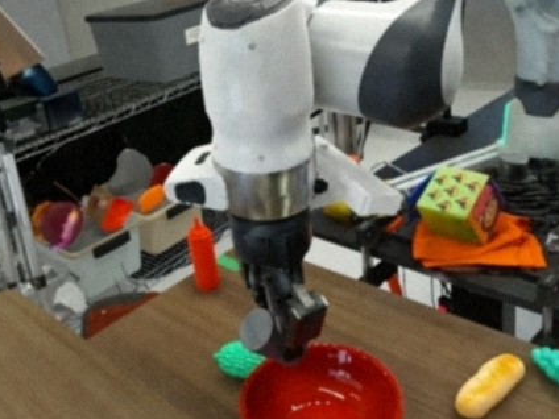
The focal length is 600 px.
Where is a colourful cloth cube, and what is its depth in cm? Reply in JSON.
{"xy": [447, 202], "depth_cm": 82.7}
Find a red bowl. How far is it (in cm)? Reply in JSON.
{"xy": [338, 388], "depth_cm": 65.3}
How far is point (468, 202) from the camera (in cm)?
81.0
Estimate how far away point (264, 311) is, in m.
0.594
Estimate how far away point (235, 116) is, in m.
0.450
